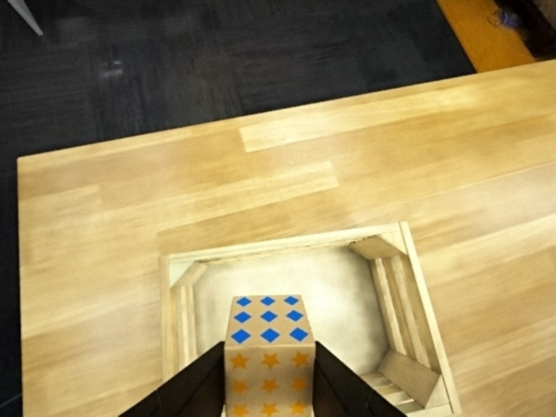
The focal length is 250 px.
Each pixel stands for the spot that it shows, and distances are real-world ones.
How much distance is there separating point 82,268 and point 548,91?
0.517 metres

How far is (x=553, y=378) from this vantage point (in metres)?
0.204

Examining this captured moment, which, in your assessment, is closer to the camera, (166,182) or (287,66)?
(166,182)

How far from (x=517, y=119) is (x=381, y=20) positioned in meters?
1.386

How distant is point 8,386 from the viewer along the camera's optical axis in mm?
747

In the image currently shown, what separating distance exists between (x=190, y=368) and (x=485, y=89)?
38.2 cm

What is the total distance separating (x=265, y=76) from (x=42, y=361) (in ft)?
3.957

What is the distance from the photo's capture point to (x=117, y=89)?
41.31 inches

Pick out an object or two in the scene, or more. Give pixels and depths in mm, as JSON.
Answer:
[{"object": "small patterned cube", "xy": [268, 366], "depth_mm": 79}]

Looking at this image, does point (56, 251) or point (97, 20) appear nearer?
point (56, 251)

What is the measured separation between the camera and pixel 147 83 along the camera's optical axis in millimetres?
1070

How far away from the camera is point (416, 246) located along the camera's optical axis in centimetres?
22.4

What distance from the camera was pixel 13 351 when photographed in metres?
0.772

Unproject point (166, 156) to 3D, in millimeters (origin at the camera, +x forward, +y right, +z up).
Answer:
(226, -102, 47)

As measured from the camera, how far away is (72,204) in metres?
0.207

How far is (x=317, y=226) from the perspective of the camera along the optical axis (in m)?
0.221

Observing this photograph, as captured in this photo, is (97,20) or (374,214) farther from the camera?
(97,20)

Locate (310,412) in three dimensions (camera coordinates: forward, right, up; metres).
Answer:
(0.084, 0.011, -0.070)
